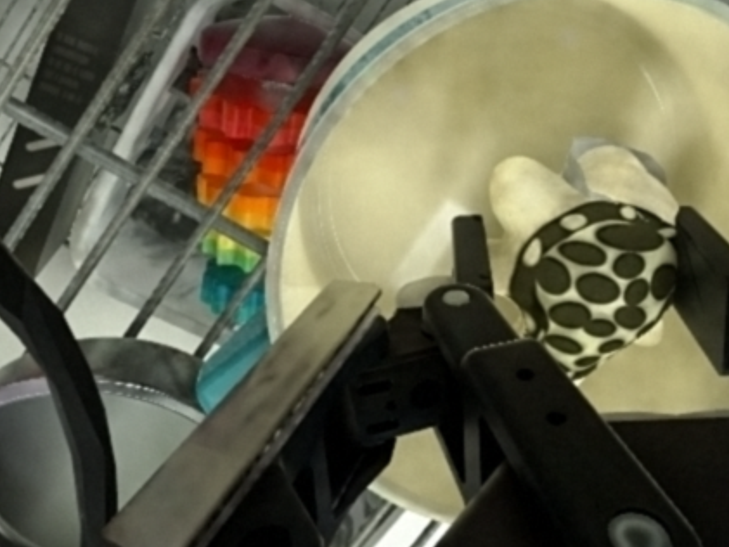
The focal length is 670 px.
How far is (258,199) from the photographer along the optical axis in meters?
0.555

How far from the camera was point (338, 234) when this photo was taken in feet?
0.626

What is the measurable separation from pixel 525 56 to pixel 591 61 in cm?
1.9

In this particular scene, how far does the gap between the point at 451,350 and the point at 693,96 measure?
115 mm

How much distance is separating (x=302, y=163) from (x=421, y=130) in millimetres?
66

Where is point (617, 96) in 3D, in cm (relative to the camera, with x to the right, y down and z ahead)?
(7.2, -5.0, 17.6)

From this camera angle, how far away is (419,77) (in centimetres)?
17.1

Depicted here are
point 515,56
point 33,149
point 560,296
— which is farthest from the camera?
point 33,149

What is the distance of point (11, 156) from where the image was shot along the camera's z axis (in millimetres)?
650

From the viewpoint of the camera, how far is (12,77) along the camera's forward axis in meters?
0.169

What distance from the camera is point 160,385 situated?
18.6cm

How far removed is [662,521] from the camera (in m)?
0.070

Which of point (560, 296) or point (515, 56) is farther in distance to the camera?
point (515, 56)

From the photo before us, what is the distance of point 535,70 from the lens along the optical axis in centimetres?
17.1

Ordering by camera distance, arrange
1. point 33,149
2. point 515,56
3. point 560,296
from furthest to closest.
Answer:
point 33,149 → point 515,56 → point 560,296

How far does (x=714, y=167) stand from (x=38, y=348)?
0.552 ft

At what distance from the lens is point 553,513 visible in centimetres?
7.6

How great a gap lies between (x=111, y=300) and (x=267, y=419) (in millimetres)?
987

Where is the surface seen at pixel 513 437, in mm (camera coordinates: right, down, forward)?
(19, 18, 85)

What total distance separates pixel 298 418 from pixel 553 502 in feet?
0.120

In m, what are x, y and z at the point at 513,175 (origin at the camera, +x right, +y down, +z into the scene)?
(0.033, -0.022, 0.143)
